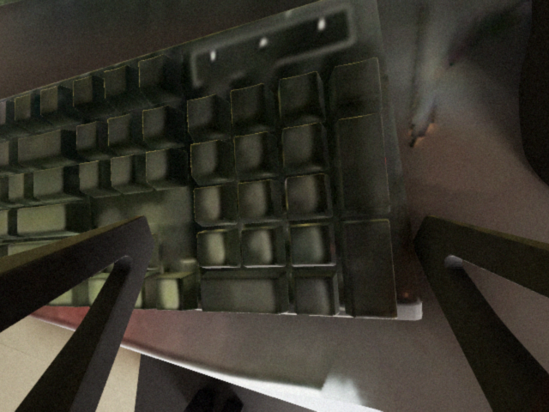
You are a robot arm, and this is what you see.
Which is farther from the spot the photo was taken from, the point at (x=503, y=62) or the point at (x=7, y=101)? point at (x=7, y=101)
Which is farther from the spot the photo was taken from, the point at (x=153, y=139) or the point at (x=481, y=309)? point at (x=153, y=139)
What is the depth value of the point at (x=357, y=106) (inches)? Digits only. 3.3
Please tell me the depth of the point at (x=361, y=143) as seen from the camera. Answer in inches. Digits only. 3.2
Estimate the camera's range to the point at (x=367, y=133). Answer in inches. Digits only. 3.2
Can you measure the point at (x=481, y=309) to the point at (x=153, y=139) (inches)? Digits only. 5.2
